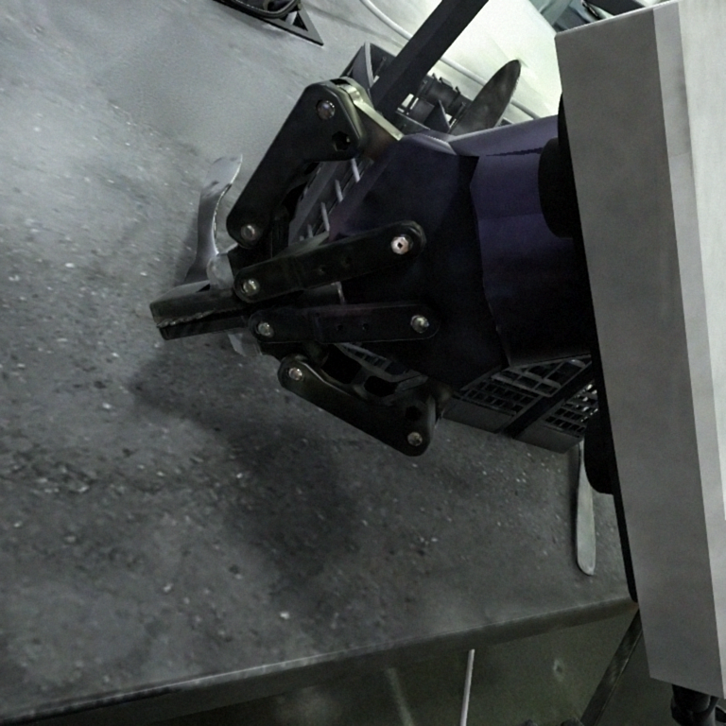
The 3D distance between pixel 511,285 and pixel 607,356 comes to 6.5 cm.
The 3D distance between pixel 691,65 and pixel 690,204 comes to 2.1 cm.
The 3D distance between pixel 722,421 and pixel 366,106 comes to 14.3 cm.
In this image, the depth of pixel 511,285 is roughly 19.2 cm.
